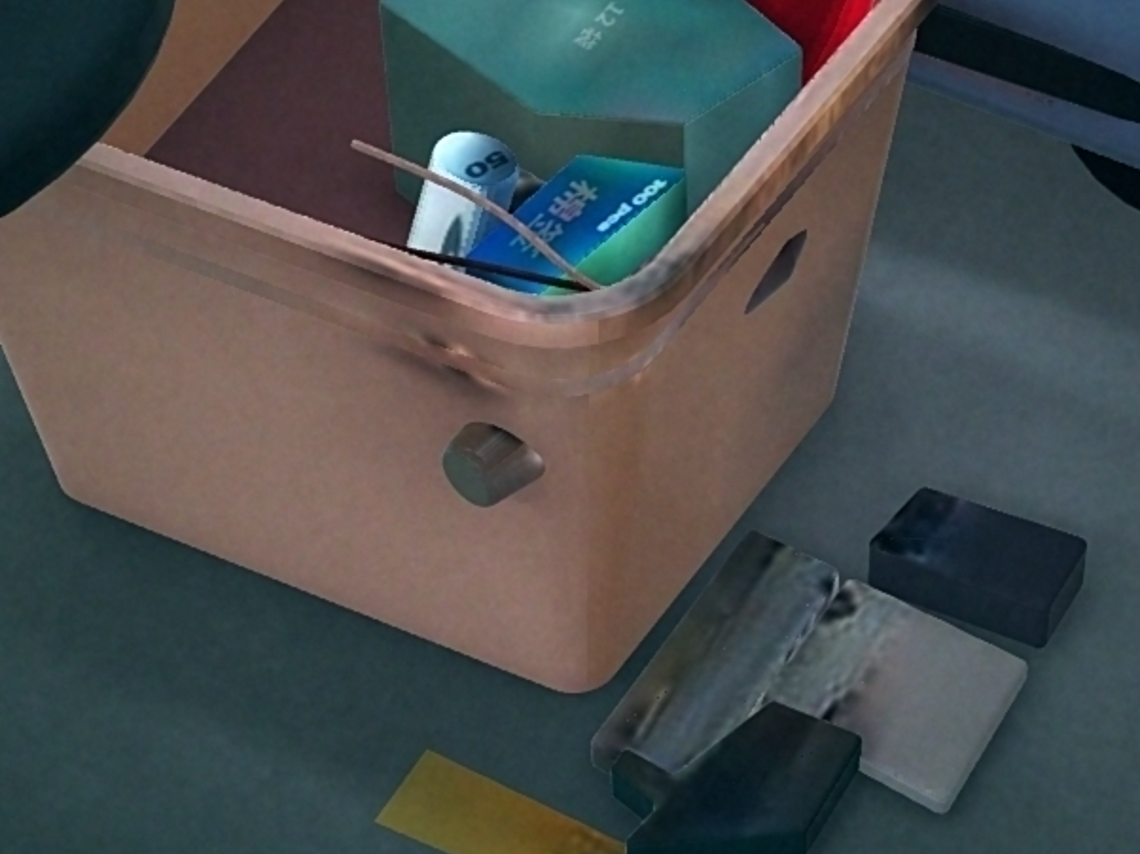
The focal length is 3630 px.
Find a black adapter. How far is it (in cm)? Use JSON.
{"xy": [976, 563], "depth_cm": 152.2}
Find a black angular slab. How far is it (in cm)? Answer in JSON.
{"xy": [750, 781], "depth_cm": 145.5}
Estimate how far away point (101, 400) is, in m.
1.502
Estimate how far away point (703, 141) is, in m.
1.421
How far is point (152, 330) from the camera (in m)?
1.435
